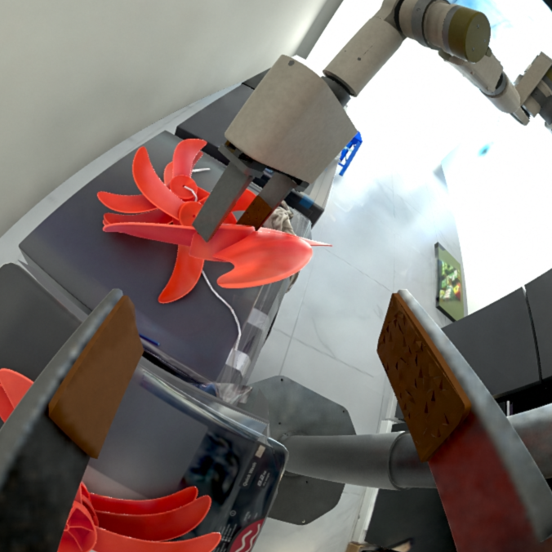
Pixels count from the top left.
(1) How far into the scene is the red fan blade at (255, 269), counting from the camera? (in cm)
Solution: Looks like 15.5 cm.
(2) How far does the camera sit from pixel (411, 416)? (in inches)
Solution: Estimated at 2.7 in.
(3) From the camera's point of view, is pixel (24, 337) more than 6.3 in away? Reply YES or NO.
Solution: YES
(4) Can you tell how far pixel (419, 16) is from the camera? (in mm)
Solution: That's 149 mm.
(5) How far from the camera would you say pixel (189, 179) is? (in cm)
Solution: The depth is 60.0 cm.
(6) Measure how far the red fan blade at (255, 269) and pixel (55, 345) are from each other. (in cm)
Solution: Roughly 35.9 cm.
